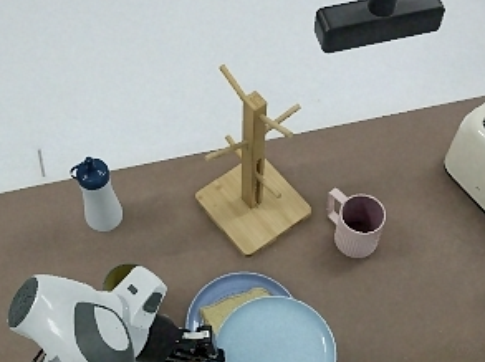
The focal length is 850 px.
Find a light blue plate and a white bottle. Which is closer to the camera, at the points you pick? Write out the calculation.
Light blue plate: at (255, 346), depth: about 129.8 cm
White bottle: at (106, 204), depth: about 150.0 cm
Depths: 129.8 < 150.0
Closer to the camera: light blue plate
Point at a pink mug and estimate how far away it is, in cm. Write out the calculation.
Pixel: (355, 222)
Opposite edges: (346, 256), (359, 195)
Size in the image = sqrt((359 - 346)^2 + (256 - 195)^2) = 62 px
Real size: about 11.4 cm
Distance = focal length * real size / size in the image = 850 * 11.4 / 62 = 156.3 cm
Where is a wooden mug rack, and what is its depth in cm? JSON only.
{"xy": [264, 214], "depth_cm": 157.6}
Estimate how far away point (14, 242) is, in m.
1.552
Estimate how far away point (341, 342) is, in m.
1.469
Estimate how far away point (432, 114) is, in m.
1.717
